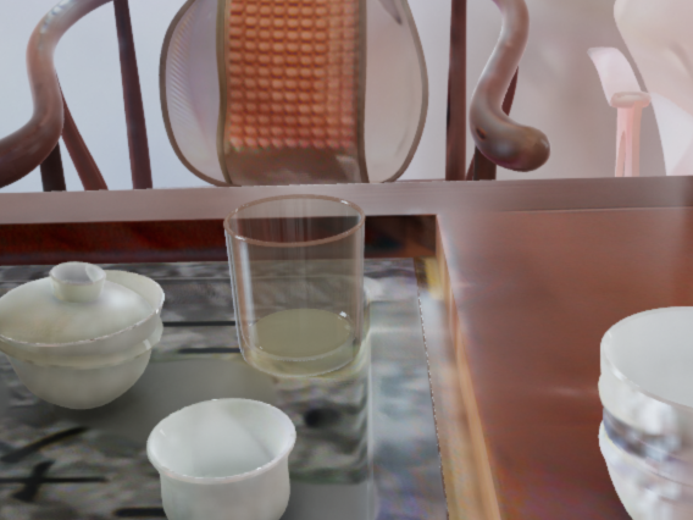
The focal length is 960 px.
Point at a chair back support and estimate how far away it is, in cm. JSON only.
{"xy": [238, 78], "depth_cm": 146.1}
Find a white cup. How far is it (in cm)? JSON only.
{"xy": [203, 444], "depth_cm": 44.2}
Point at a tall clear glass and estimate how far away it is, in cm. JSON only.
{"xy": [271, 266], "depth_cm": 50.9}
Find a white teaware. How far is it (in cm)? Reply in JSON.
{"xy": [96, 300], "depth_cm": 50.1}
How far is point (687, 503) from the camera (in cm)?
30.0
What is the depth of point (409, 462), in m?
0.44
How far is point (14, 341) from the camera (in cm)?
47.2
